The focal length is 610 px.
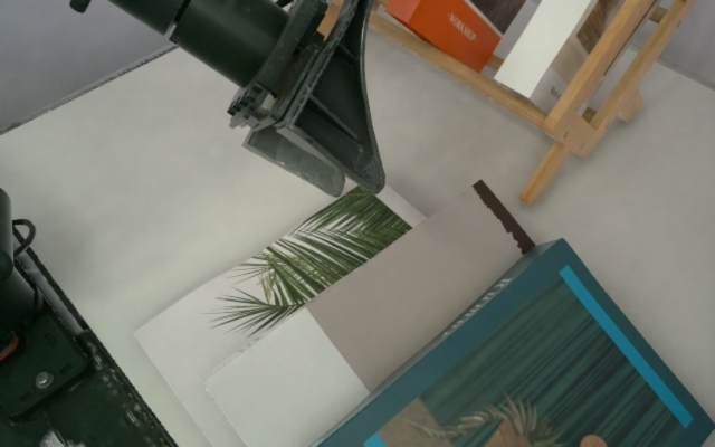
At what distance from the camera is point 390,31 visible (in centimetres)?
66.5

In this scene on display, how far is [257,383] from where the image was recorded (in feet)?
1.358

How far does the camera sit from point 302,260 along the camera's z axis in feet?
1.772

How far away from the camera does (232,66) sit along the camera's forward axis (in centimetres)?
37.7

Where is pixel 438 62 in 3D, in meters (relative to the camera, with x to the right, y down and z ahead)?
(0.084, -0.167, 0.633)

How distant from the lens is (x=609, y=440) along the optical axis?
42.4cm

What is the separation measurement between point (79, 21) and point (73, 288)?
387mm

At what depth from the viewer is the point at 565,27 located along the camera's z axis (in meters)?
0.514

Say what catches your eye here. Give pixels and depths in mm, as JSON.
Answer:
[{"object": "wooden shelf", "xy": [627, 101], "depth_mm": 645}]

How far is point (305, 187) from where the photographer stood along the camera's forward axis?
64.7cm

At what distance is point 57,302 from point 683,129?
68.2 centimetres

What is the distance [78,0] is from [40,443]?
0.339 meters

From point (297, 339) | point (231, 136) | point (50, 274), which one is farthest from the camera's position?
point (231, 136)

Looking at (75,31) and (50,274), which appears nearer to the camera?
(50,274)

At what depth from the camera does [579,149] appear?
2.048 feet

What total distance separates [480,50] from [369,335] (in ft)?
1.287

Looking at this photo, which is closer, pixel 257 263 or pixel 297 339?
pixel 297 339

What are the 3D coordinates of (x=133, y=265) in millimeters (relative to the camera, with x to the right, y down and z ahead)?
(-215, 40, 588)
